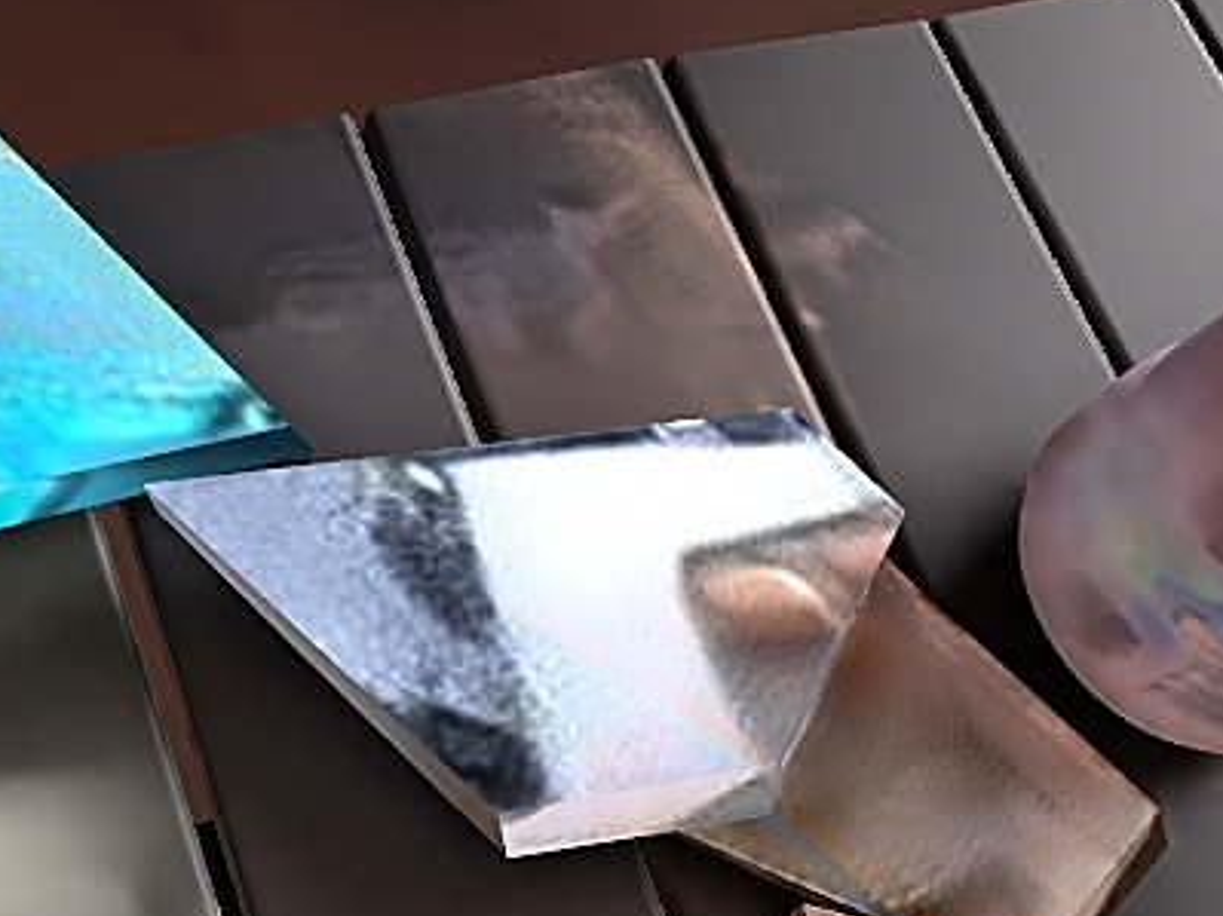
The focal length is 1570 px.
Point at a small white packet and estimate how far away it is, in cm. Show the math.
Pixel: (718, 559)
Opposite edges: (517, 441), (565, 848)
Span in pixels = sqrt((565 - 517)^2 + (848 - 441)^2) = 410 px
Physical span ≈ 5.7 cm
Depth = focal length * physical span / span in pixels = 1570 * 5.7 / 410 = 21.8 cm
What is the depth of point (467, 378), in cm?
25.6
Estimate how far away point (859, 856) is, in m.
0.227
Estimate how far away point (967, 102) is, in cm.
29.9
